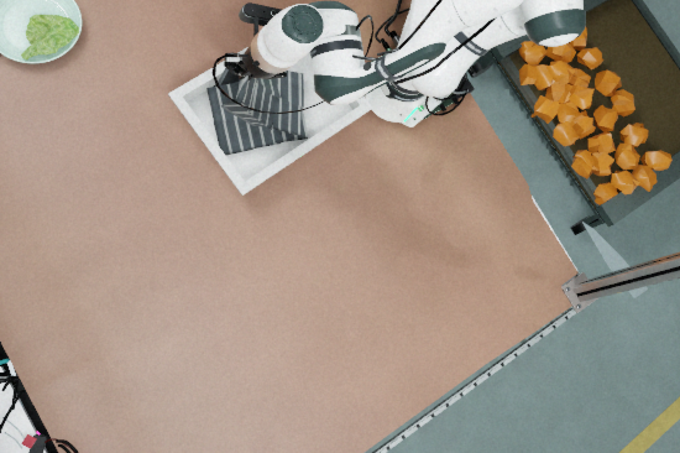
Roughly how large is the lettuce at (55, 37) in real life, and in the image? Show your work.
Actual span ≈ 10.1 cm
Endpoints: (26, 37), (73, 37)
Span in the image = 73 − 26 = 47 px
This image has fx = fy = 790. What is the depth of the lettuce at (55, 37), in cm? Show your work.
Distance from the camera = focal length × actual span / span in the image = 790 × 10.1 / 47 = 169.8 cm
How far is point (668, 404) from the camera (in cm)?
272.4
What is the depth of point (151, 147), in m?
1.753
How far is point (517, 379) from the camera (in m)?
2.608
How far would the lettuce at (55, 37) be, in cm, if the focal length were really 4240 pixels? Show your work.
Distance from the camera = focal length × actual span / span in the image = 4240 × 10.1 / 47 = 911.1 cm
